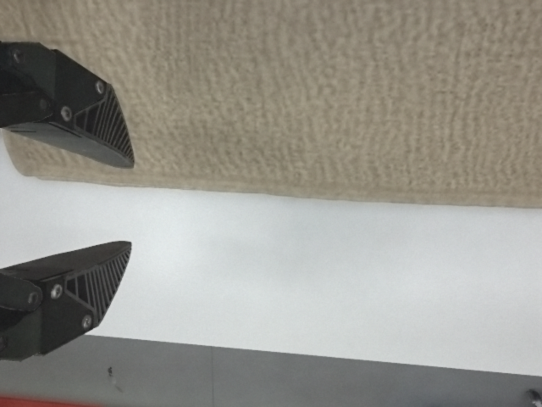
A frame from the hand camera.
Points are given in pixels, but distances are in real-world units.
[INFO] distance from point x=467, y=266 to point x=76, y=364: 73.9 inches
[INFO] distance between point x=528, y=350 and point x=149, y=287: 12.6 inches
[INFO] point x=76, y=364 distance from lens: 64.8 inches
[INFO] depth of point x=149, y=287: 11.6 inches
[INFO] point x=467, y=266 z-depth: 10.2 inches
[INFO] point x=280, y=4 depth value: 7.3 inches
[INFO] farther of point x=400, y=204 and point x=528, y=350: point x=528, y=350
